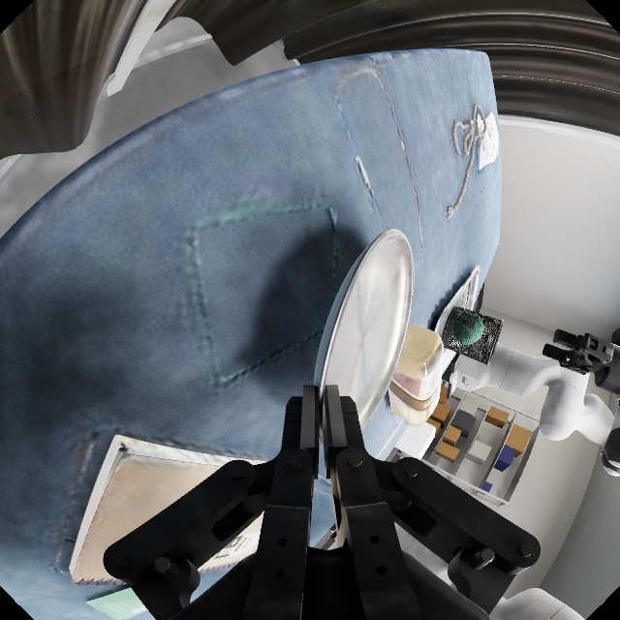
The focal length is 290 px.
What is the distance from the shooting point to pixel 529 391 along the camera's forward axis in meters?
0.557

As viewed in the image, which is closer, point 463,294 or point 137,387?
point 137,387

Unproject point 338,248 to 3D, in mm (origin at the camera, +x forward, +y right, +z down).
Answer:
(198, 20, -43)

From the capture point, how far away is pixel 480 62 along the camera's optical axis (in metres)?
0.344

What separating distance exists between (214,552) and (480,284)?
0.786 m

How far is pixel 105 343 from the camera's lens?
0.338 ft

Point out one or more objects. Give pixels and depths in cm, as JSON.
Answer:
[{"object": "white snack bag", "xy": [491, 144], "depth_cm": 40.2}, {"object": "silver metal tray", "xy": [467, 298], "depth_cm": 55.6}, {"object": "round silver metal dish", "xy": [356, 349], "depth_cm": 17.3}, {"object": "rope", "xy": [465, 146], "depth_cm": 32.4}, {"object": "black mesh holder", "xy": [499, 325], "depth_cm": 40.9}]

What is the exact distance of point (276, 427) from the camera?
8.23 inches

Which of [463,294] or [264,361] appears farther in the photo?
[463,294]

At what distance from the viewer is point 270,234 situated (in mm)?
153

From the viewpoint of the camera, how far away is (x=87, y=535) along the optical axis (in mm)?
93

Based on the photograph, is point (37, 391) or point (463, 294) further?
point (463, 294)

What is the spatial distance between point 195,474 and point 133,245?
5.32 inches

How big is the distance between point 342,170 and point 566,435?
0.765m

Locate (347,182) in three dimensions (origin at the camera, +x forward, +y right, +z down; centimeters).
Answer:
(18.4, 2.6, -8.8)

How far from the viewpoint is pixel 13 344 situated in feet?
0.229

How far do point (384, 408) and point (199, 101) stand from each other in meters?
0.388

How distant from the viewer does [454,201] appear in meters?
0.354
